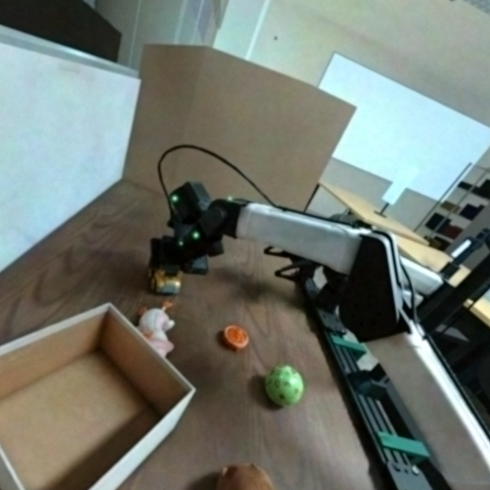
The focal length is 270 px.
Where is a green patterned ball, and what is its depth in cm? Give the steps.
Pixel: (284, 388)
Opposite edges: (265, 385), (302, 385)
Apparent span = 302 − 265 = 37 px
True span ≈ 6.3 cm
Depth = focal length × true span / apparent span = 270 × 6.3 / 37 = 46.0 cm
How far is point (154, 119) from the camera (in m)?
1.04
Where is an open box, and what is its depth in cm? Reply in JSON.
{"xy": [50, 432], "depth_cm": 33.9}
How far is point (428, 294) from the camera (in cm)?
71.8
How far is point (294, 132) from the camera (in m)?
1.06
